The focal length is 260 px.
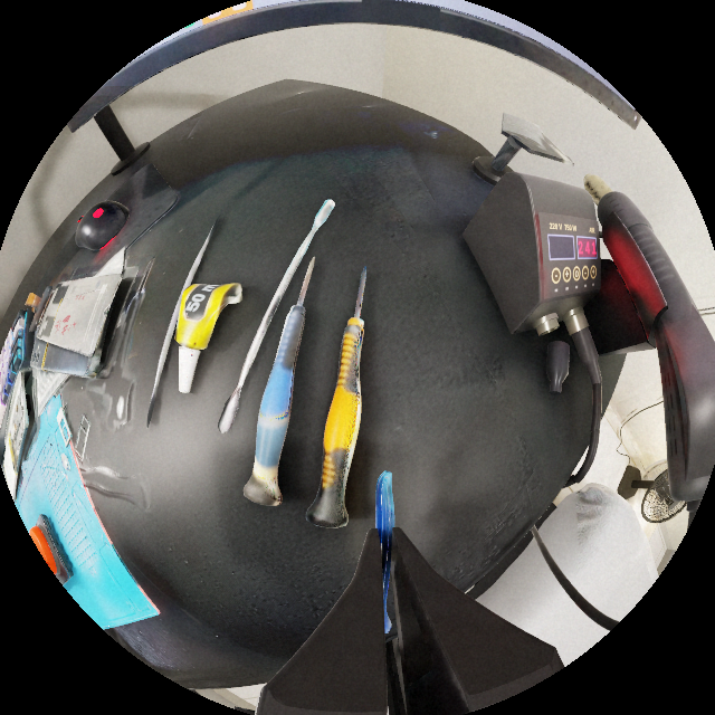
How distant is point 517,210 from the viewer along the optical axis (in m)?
0.10

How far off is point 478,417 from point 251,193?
0.790 feet

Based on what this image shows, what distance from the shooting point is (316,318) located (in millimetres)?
144

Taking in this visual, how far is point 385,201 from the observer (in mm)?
173

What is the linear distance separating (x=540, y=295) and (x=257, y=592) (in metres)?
0.23

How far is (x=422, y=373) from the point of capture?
13.5cm

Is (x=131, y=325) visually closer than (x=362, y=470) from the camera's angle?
No

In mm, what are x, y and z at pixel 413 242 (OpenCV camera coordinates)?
(38, -78, 160)

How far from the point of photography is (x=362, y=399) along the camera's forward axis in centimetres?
13.1

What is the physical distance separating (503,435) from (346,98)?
473 millimetres

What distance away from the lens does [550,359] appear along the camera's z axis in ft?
0.42

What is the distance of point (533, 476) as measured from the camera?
0.12 meters

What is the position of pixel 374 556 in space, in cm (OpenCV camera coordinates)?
(0.5, 6.0, 6.1)

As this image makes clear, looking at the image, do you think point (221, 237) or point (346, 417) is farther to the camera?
point (221, 237)

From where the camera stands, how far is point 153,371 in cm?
13.4

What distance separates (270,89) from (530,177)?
558mm

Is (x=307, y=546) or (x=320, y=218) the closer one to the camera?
(x=307, y=546)
